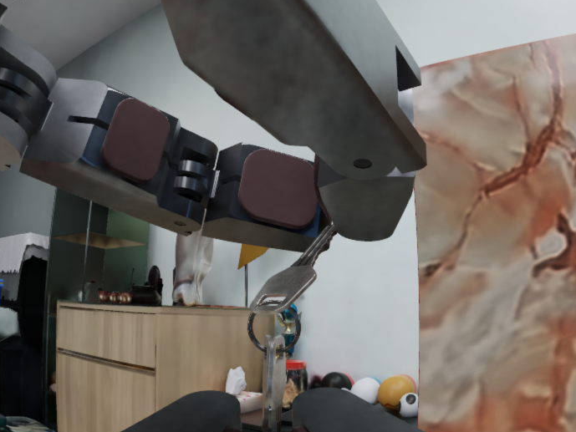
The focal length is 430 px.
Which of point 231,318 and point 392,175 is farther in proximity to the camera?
point 231,318

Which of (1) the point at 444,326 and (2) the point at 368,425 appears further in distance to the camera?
(1) the point at 444,326

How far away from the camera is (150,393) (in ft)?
3.729

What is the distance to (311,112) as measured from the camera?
0.305 feet

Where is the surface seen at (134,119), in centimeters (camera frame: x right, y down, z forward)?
(-5.5, -3.4, 14.6)

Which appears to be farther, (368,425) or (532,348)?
(532,348)

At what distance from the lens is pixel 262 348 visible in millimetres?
137

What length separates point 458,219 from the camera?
1.176ft

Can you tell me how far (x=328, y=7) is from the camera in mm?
74

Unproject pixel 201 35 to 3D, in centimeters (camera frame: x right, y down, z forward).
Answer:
(-1.6, -3.3, 7.4)

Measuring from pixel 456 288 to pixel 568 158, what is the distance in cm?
14.9

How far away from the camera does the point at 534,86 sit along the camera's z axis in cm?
34.7

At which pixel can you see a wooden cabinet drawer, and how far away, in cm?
(84, 327), 134.5 cm

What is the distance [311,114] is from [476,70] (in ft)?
1.180

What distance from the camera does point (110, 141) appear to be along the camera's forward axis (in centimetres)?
13.8

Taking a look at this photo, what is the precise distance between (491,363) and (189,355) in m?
1.064

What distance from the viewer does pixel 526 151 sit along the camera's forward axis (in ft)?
1.114

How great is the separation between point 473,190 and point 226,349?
3.843ft
